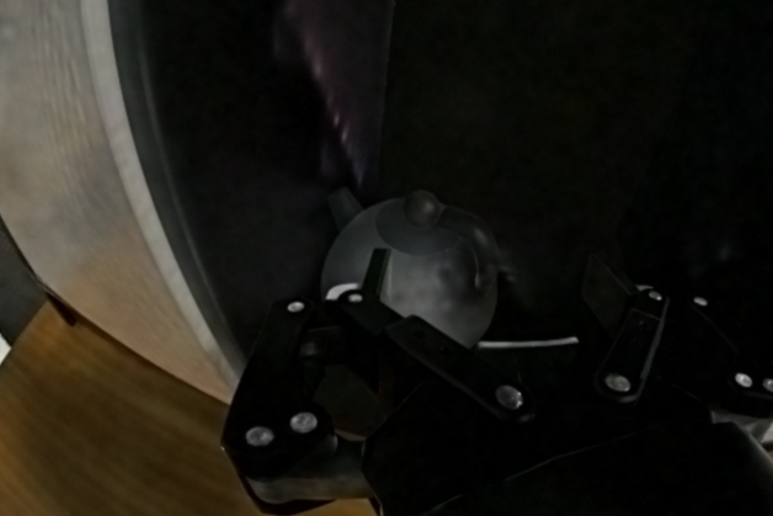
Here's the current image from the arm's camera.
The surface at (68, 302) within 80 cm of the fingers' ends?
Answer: Yep
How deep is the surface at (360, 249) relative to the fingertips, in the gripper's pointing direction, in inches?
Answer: 2.0 in
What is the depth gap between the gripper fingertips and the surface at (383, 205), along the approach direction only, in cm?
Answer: 8.6 cm
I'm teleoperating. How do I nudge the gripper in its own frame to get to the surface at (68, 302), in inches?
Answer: Left by 13.5 in; down by 2.6 in; forward by 1.4 in
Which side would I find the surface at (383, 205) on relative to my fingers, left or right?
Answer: Left
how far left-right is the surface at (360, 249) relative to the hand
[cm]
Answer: Left by 6.6 cm
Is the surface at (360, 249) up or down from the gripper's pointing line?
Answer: Down
